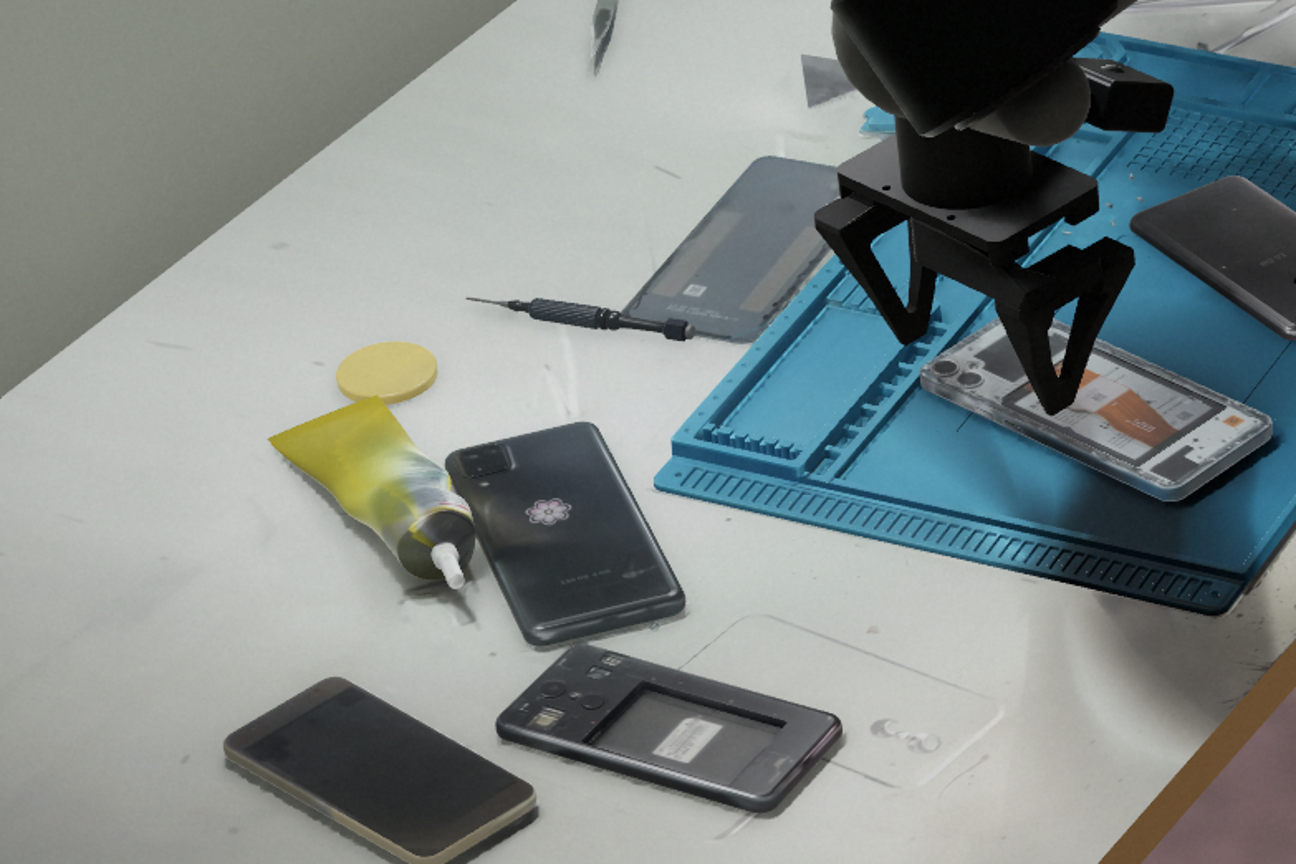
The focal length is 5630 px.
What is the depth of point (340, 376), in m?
2.76
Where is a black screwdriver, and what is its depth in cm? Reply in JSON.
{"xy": [578, 318], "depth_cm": 278.6}
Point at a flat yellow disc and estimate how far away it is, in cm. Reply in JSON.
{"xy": [391, 364], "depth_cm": 276.8}
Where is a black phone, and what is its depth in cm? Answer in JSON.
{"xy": [580, 499], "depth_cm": 264.8}
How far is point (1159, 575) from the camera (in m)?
2.57
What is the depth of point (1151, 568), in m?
2.57
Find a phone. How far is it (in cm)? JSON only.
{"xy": [412, 762], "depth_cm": 248.5}
